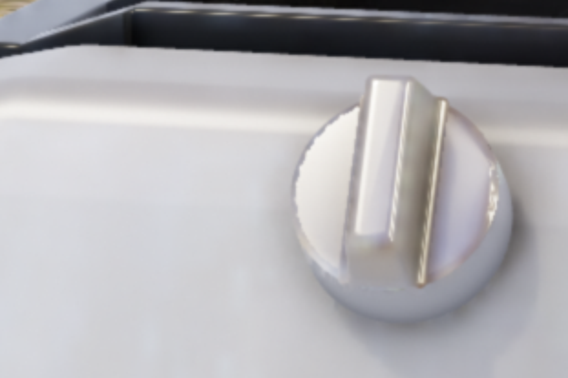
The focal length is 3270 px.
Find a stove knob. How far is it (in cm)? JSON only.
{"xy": [380, 220], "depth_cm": 65.7}
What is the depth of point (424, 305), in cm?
67.8
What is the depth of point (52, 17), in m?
0.820
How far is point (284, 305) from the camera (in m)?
0.692
